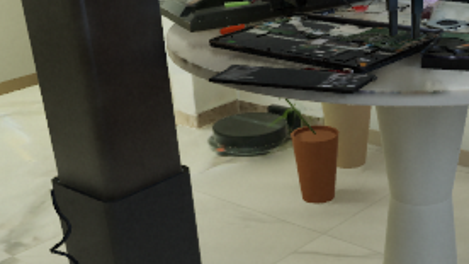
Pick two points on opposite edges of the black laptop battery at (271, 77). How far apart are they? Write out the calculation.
Actual size ~ 25.0 cm
Edge pixels: (214, 76), (370, 81)
Size in pixels = sqrt((370 - 214)**2 + (81 - 76)**2) = 156 px
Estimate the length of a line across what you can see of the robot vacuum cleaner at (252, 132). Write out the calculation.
Actual size ~ 31.6 cm
Edge pixels: (212, 132), (286, 132)
Size in pixels = 286 - 212 = 74 px
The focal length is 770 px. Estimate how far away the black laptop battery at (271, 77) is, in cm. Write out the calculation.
Depth = focal length * actual size / size in pixels = 770 * 25.0 / 156 = 123.4 cm
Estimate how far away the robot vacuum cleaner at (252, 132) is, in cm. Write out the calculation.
Depth = focal length * actual size / size in pixels = 770 * 31.6 / 74 = 328.8 cm
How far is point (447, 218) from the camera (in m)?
1.727
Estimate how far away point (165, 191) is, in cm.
116.1
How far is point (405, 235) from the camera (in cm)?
173.0
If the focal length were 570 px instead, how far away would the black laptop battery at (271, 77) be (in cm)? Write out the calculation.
Depth = focal length * actual size / size in pixels = 570 * 25.0 / 156 = 91.3 cm
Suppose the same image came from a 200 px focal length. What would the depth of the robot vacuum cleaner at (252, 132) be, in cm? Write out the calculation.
Depth = focal length * actual size / size in pixels = 200 * 31.6 / 74 = 85.4 cm
